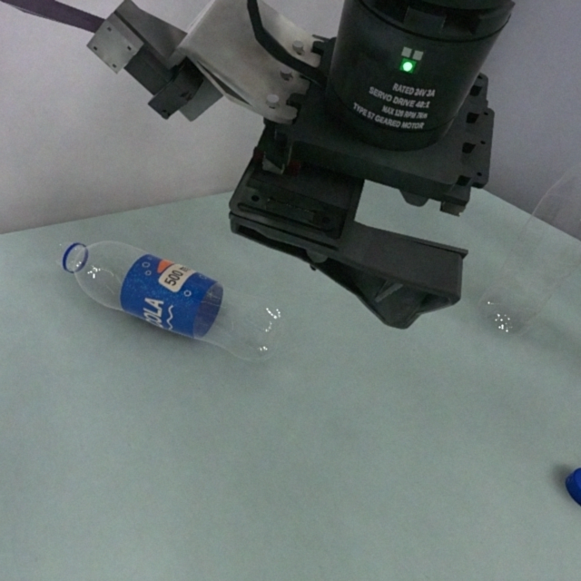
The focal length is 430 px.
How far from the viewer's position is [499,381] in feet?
1.383

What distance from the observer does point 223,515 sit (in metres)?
0.289

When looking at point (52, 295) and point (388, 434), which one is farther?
point (52, 295)

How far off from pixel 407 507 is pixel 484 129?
0.839 feet

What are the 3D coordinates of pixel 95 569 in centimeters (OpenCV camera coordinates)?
(-11.4, 16.4, 25.5)

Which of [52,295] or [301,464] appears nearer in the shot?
[301,464]

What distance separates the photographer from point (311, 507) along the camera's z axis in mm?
302

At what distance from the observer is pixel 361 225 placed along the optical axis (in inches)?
7.39

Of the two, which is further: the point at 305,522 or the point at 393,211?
the point at 393,211

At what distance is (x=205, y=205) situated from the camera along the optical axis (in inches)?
23.56

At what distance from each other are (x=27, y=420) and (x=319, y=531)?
0.736 feet

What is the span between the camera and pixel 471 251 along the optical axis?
24.03 inches

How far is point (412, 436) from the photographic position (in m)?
0.359

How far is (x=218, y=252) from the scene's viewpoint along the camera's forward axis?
0.517m

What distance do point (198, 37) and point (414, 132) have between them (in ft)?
0.315

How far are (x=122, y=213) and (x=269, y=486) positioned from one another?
1.291 ft

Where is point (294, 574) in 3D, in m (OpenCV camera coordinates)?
(0.003, 0.175, 0.268)
